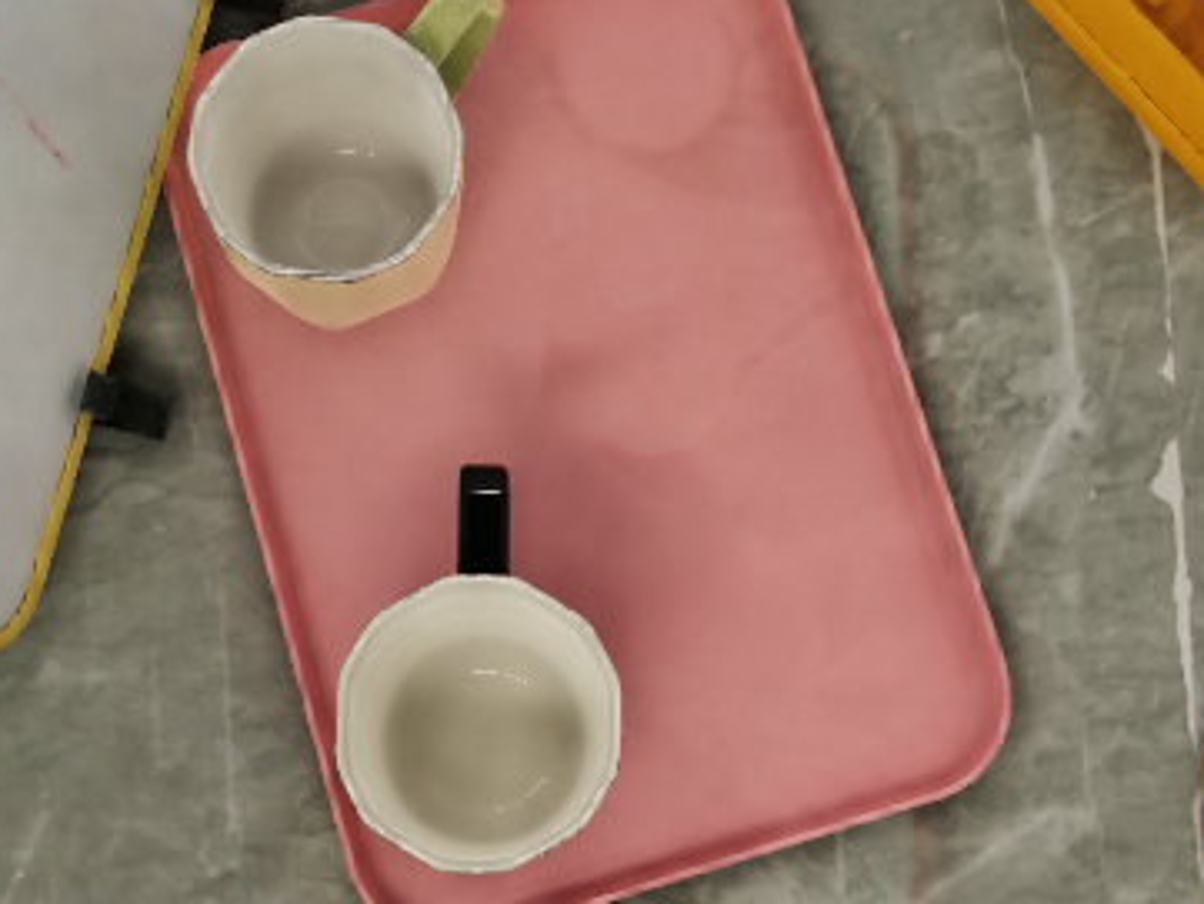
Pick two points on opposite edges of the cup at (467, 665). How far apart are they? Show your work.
True span: about 8.1 cm
Edges: (380, 612), (619, 758)
Apparent span = sqrt((619 - 380)^2 + (758 - 612)^2) = 280 px
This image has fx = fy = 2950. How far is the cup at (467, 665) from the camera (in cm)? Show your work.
Depth = focal length * true span / apparent span = 2950 * 8.1 / 280 = 85.3 cm
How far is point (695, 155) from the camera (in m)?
1.007
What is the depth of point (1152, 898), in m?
0.949
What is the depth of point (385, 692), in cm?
92.4
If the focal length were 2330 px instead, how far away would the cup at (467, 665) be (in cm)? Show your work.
Depth = focal length * true span / apparent span = 2330 * 8.1 / 280 = 67.4 cm
